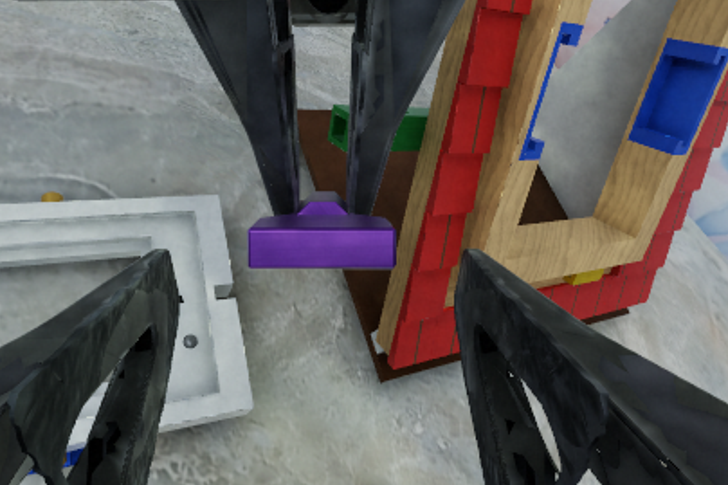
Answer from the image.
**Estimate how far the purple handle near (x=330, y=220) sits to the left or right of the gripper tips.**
Right 0.3 cm

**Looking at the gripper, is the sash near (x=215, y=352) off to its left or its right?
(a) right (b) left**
b

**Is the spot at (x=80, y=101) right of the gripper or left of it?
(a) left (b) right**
a

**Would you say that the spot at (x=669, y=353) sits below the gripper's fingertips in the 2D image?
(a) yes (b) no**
a

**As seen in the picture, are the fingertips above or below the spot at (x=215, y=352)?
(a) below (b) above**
b

